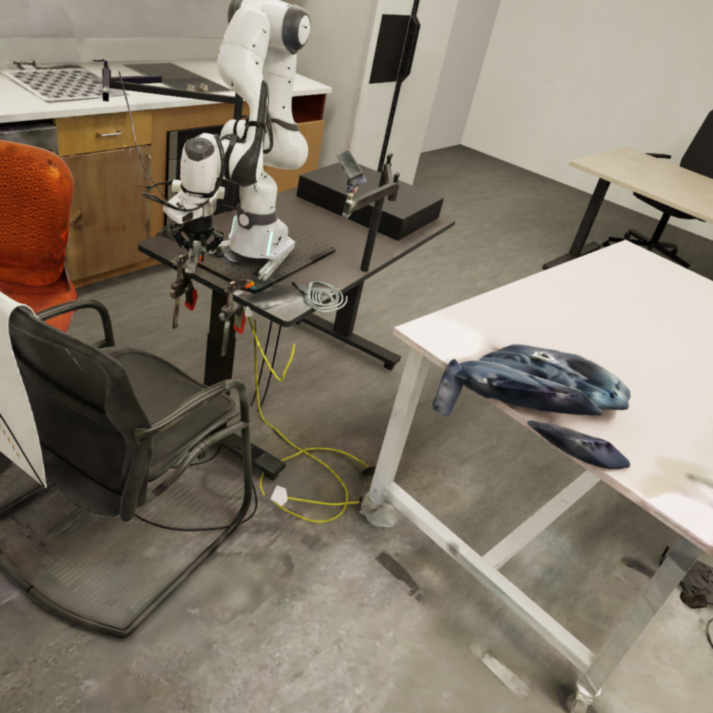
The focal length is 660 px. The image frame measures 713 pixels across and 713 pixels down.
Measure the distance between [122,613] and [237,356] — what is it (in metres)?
1.326

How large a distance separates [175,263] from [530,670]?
1.613 meters

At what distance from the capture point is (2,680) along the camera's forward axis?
1672 millimetres

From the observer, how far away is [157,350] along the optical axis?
2.909 metres

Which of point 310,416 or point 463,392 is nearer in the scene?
point 310,416

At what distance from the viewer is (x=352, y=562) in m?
2.180

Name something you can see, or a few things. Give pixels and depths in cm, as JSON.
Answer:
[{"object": "black chair", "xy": [113, 393], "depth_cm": 141.4}, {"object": "dark blue jacket", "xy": [544, 380], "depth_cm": 163.7}, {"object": "calibration board", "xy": [70, 76], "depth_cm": 297.4}, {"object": "coiled cord", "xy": [308, 296], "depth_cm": 199.8}]

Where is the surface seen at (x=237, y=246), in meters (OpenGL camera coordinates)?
(-0.369, 0.339, -2.055)

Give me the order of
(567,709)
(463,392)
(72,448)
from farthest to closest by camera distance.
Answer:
(463,392) > (567,709) > (72,448)

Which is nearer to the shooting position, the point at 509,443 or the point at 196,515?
the point at 196,515

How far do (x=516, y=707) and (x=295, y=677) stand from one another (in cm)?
63.1

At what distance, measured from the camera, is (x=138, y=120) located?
9.542ft

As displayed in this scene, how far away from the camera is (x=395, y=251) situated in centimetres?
242.2

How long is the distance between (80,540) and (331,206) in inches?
58.38

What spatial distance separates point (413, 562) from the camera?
7.314 ft

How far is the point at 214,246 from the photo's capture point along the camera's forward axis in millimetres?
1777

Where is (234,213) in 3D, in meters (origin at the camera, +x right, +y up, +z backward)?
(-0.445, 0.521, -2.420)

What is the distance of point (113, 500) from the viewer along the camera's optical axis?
5.596 ft
